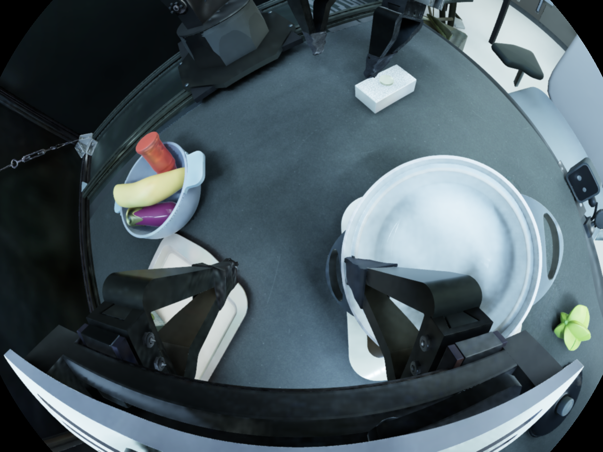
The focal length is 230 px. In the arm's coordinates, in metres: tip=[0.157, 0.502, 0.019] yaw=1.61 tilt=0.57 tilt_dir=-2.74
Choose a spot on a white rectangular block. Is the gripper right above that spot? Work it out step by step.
White rectangular block: pixel (399, 86)
Spot straight below the gripper: (314, 269)
Gap right in the picture ≈ 0.107 m
Gap up in the picture ≈ 0.196 m
Picture right, in the arm's axes = (cos(yaw), sin(yaw)) = (cos(1.61), sin(1.61)) = (-0.039, 0.999)
Picture up, in the arm's axes = (-sin(yaw), cos(yaw)) = (-0.999, -0.039)
Move = gap right · picture right + gap up · picture up = 0.107 · (-0.039, 0.999) + 0.196 · (-0.999, -0.039) = (-0.200, 0.099) m
Target = tip + move = (0.157, 0.502) + (-0.200, 0.099) = (-0.043, 0.601) m
Length of the move = √((-0.200)² + 0.099²) = 0.223 m
Lined up (within 0.02 m)? 0.223 ≥ 0.02, so no
